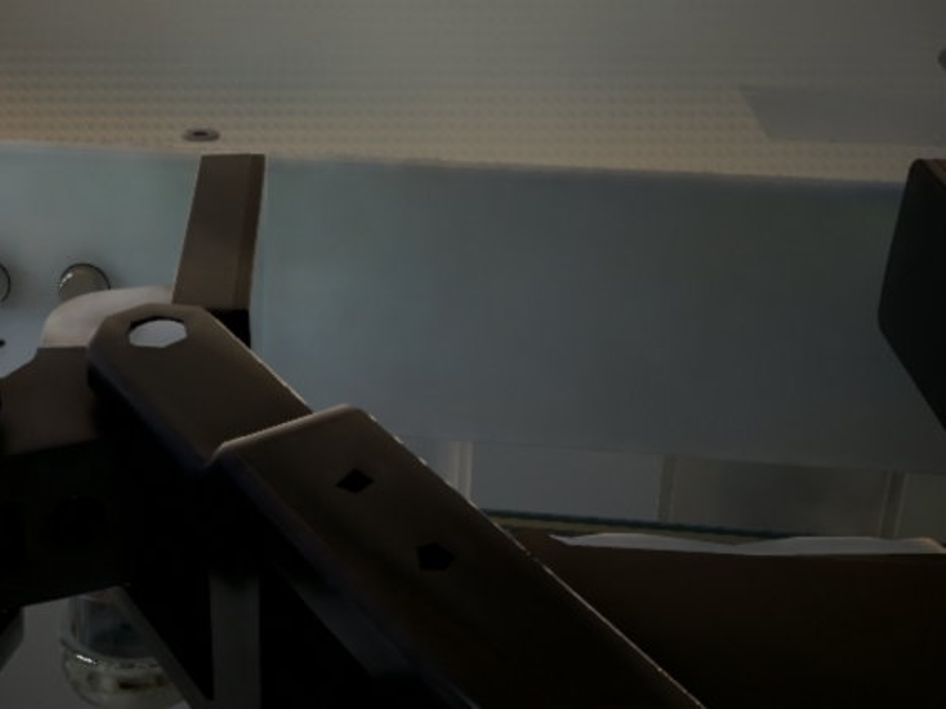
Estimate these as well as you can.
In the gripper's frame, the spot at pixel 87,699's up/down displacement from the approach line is 16.6 cm down.
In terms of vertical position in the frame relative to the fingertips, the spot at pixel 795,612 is further down.
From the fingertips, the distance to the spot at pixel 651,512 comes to 24.2 cm.
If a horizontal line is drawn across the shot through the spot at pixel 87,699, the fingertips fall above it.
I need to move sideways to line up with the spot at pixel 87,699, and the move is 8.1 cm left.
